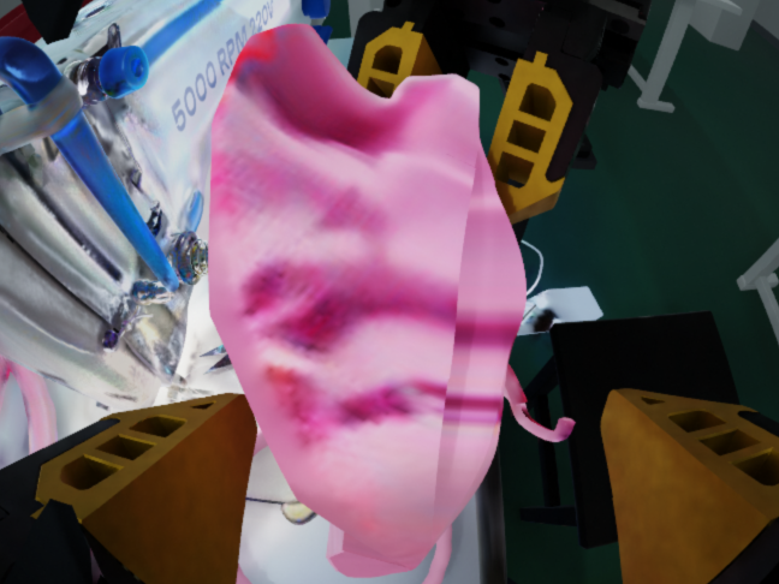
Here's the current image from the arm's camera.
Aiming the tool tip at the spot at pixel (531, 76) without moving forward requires 1.2 inches to the right and 3.1 inches up.
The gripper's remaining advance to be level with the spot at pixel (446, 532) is 1.8 inches.
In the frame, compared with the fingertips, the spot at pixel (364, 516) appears lower.
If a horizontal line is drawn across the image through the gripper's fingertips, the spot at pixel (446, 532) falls below it.
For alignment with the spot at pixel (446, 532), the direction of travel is right.
